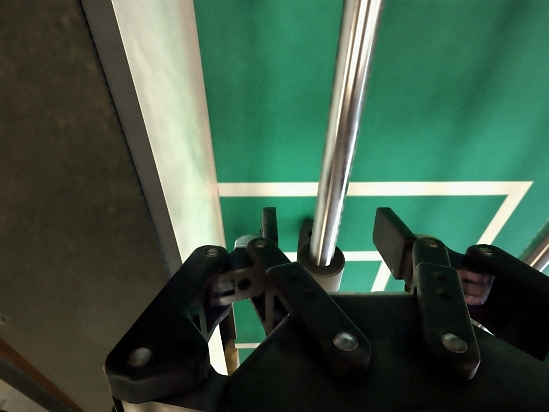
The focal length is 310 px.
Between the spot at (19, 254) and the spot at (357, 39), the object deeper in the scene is the spot at (19, 254).
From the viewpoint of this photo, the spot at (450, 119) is 225 millimeters away.
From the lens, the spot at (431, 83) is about 208 millimeters away.
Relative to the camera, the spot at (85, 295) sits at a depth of 161 millimeters.
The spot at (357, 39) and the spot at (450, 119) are 149 millimeters apart.
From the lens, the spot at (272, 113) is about 218 millimeters away.
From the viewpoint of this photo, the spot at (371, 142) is 236 millimeters away.
